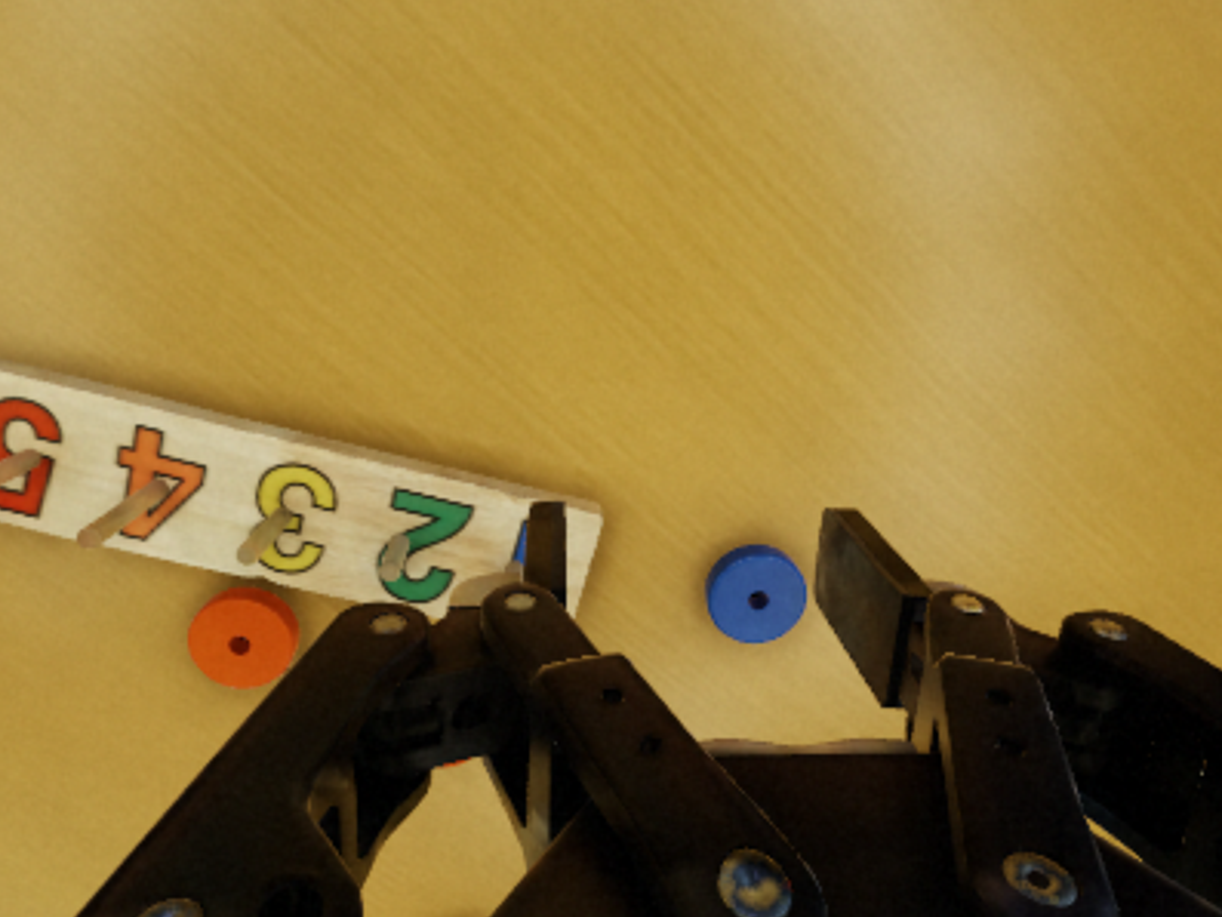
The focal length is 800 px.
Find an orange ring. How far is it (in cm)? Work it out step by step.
Pixel: (217, 650)
Edges: (188, 638), (298, 638)
Span in the image = 298 - 188 = 110 px
Physical span ≈ 3.8 cm
Distance = focal length × physical span / span in the image = 800 × 3.8 / 110 = 27.6 cm
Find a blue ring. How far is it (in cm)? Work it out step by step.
Pixel: (755, 623)
Edges: (705, 593), (805, 593)
Span in the image = 805 - 705 = 100 px
Physical span ≈ 3.7 cm
Distance = focal length × physical span / span in the image = 800 × 3.7 / 100 = 29.6 cm
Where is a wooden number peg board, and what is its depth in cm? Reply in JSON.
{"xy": [223, 469], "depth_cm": 26.7}
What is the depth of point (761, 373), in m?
0.284
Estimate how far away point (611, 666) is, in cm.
9.6
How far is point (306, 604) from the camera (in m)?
0.296
